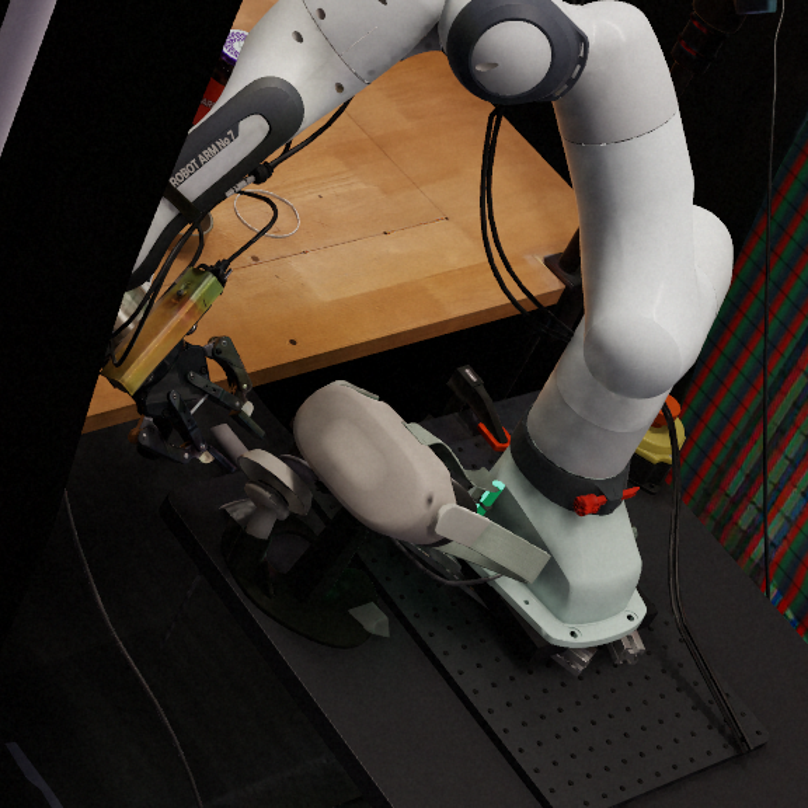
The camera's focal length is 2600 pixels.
Query: Distance from the white vr headset at (399, 467) to the white curved disc at (264, 490)?
Result: Roughly 0.17m.
Query: How long is the white vr headset at (399, 467) please?
Result: Roughly 0.29m.
Query: Please report the distance between the lens and the white vr headset at (399, 467).
Result: Roughly 2.44m.
